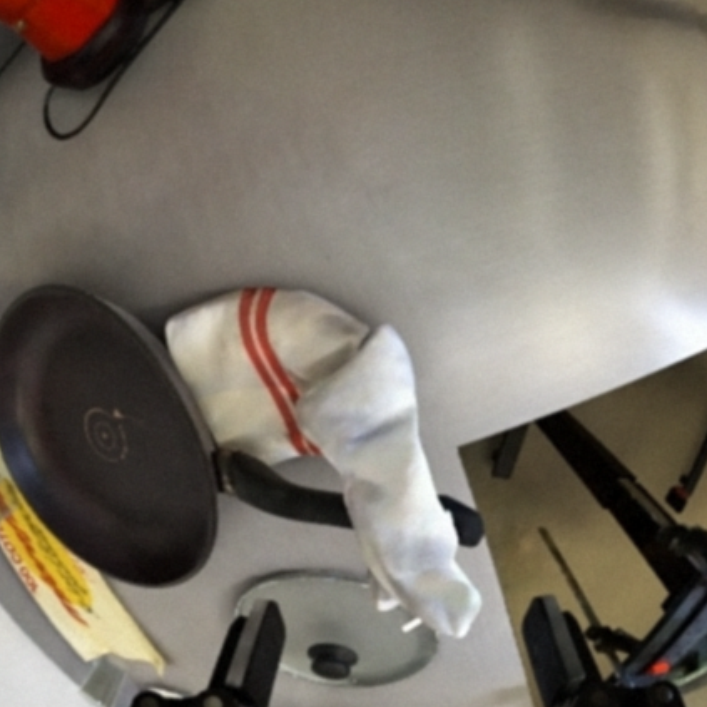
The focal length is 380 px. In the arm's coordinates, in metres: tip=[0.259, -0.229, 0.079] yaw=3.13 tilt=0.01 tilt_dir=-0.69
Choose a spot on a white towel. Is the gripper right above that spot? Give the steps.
White towel: pixel (253, 381)
Going straight down, the gripper lands at: (403, 505)
Offset right in the image ≈ -0.106 m
Offset up in the image ≈ 0.031 m
Image right, in the arm's axes = (cos(yaw), sin(yaw)) = (cos(3.13), sin(3.13)) = (-1.000, 0.012)
Image up, in the arm's axes = (-sin(yaw), cos(yaw)) = (-0.012, -1.000)
Move = offset right * image right + offset up * image up = -0.106 * (-1.000, 0.012) + 0.031 * (-0.012, -1.000) = (0.106, -0.032) m
New position = tip + move = (0.259, -0.229) + (0.106, -0.032) = (0.365, -0.261) m
Length of the move = sqrt(0.106^2 + (-0.032)^2) = 0.111 m
Lined up (within 0.02 m)? 0.111 >= 0.02, so no
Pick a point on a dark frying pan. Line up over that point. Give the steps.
Dark frying pan: pixel (142, 450)
Going straight down, the gripper lands at: (403, 505)
Offset right in the image ≈ -0.247 m
Offset up in the image ≈ -0.046 m, after correcting for the viewing angle (in raw pixels, the point is above the landing spot)
Image right, in the arm's axes = (cos(yaw), sin(yaw)) = (cos(3.13), sin(3.13)) = (-1.000, 0.012)
Image up, in the arm's axes = (-sin(yaw), cos(yaw)) = (-0.012, -1.000)
Move = offset right * image right + offset up * image up = -0.247 * (-1.000, 0.012) + (-0.046) * (-0.012, -1.000) = (0.248, 0.043) m
New position = tip + move = (0.259, -0.229) + (0.248, 0.043) = (0.507, -0.186) m
Length of the move = sqrt(0.248^2 + 0.043^2) = 0.252 m
Lined up to begin with (within 0.02 m)? 0.252 >= 0.02, so no
